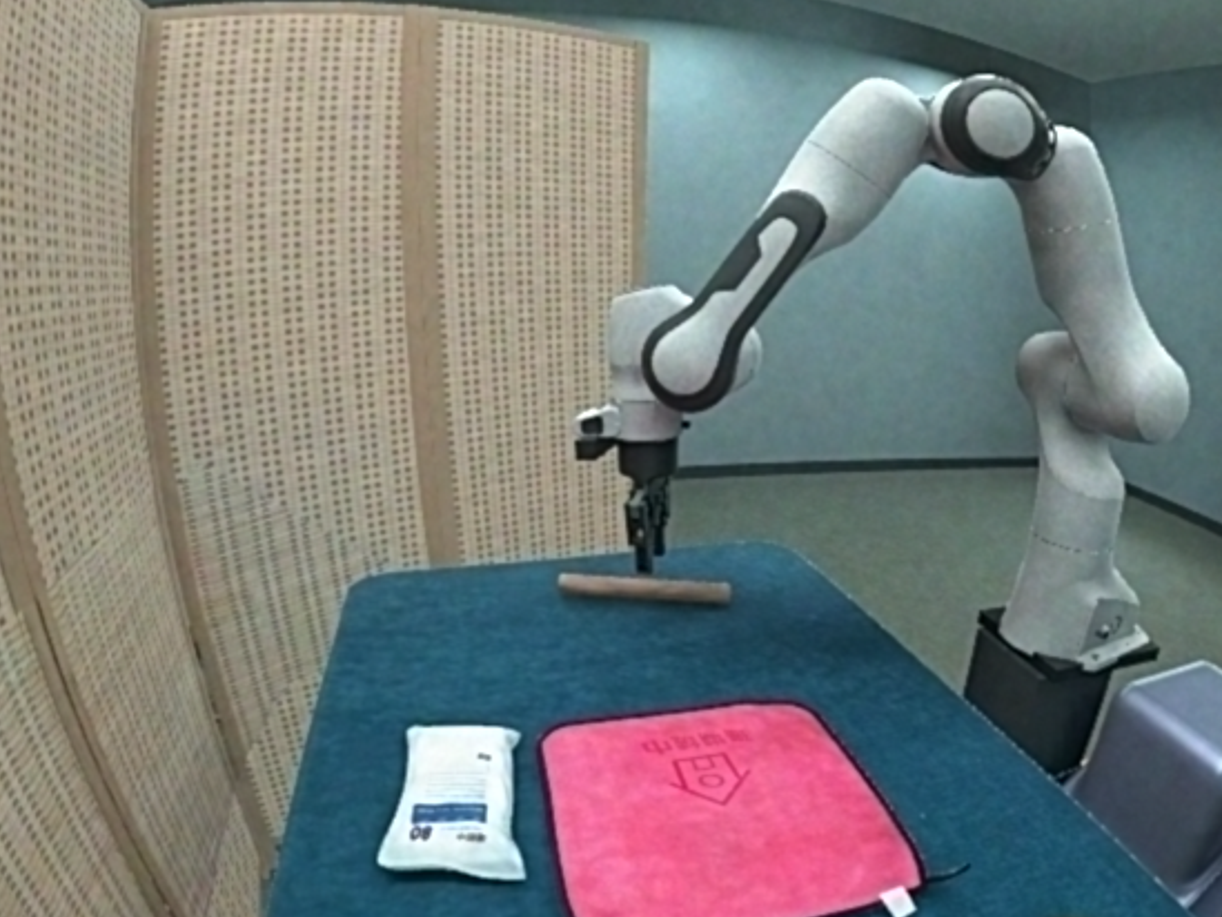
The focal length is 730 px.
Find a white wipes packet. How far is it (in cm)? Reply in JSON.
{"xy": [446, 806], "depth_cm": 53.8}
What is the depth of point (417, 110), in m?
1.080
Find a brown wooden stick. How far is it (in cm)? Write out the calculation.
Location: (713, 593)
Endpoints: (558, 583), (729, 593)
Size in pixels = sqrt((729 - 558)**2 + (593 - 583)**2) = 171 px
True size ~ 23.3 cm
Depth = focal length * true size / size in pixels = 730 * 23.3 / 171 = 99.5 cm
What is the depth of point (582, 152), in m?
1.308
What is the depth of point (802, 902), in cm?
48.6
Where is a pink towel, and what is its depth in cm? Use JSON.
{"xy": [628, 795], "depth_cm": 60.0}
